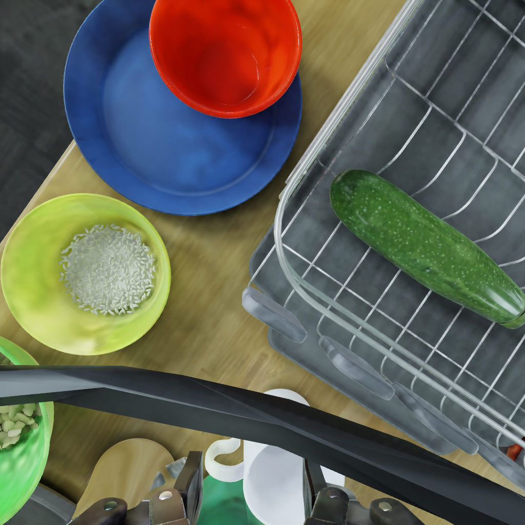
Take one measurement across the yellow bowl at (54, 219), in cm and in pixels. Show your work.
Real size ~ 12.0 cm
Edges: (85, 193), (85, 355)
Size in the image = 355 - 193 = 162 px
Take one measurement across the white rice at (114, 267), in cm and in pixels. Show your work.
Real size ~ 7.3 cm
Edges: (72, 288), (150, 250)
Size in the image = sqrt((150 - 72)**2 + (288 - 250)**2) = 87 px
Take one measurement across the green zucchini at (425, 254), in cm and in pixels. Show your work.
Real size ~ 4.3 cm
Edges: (410, 276), (448, 224)
Size in the image = sqrt((448 - 410)**2 + (276 - 224)**2) = 64 px
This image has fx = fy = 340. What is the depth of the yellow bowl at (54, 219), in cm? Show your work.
Distance from the camera = focal length * real size / size in the image = 340 * 12.0 / 162 = 25.2 cm
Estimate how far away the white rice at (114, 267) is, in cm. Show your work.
Distance from the camera = focal length * real size / size in the image = 340 * 7.3 / 87 = 28.5 cm
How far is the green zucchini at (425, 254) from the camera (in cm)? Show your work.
Distance from the camera = focal length * real size / size in the image = 340 * 4.3 / 64 = 22.8 cm
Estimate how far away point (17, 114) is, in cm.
97.5
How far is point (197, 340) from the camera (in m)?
0.307
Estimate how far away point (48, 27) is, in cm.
96.8
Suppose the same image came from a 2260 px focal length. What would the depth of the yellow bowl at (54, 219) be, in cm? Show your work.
Distance from the camera = focal length * real size / size in the image = 2260 * 12.0 / 162 = 167.4 cm
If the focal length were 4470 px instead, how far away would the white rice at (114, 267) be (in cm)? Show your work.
Distance from the camera = focal length * real size / size in the image = 4470 * 7.3 / 87 = 375.1 cm
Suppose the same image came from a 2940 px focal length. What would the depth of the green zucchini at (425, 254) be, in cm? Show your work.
Distance from the camera = focal length * real size / size in the image = 2940 * 4.3 / 64 = 197.5 cm
